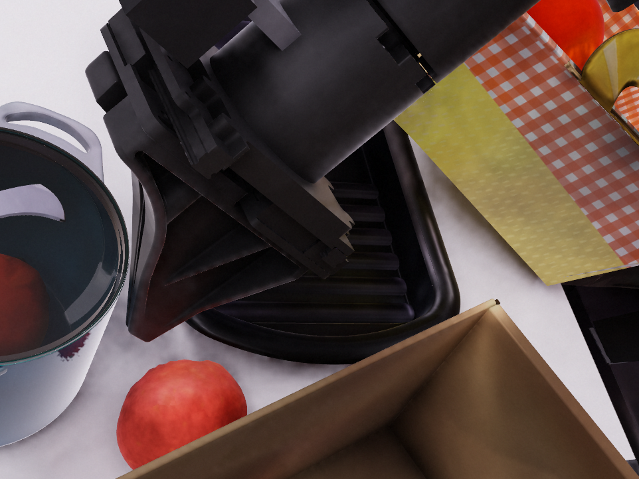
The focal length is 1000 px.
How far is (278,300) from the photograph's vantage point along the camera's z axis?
0.506 metres

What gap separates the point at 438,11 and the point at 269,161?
70mm

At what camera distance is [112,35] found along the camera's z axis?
33.6cm

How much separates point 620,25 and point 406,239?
0.282 meters

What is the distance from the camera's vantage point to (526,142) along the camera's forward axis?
19.97 inches

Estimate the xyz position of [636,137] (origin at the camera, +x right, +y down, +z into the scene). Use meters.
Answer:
(0.150, -0.048, 0.482)

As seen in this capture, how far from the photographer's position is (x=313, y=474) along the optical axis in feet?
1.485

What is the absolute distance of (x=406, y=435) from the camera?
1.551 ft

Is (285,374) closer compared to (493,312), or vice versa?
(493,312)

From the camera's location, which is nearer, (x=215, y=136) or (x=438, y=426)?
(x=215, y=136)

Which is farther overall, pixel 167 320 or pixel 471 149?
pixel 471 149

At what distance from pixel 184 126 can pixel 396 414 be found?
8.59 inches

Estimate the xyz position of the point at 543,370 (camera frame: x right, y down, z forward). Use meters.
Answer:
(0.086, 0.051, 0.392)

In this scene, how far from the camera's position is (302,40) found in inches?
12.57

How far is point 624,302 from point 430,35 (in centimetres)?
39.3

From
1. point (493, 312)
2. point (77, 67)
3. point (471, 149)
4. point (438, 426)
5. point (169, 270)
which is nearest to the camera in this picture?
point (169, 270)

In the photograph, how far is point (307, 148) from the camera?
0.329 m

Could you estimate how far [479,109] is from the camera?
0.503m

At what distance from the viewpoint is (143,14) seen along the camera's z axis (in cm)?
25.1

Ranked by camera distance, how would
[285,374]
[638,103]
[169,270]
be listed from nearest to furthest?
[169,270], [285,374], [638,103]

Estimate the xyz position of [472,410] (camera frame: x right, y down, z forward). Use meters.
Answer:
(0.065, 0.073, 0.430)

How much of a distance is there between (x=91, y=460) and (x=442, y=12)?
0.241 m

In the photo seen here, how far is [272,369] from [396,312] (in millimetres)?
78
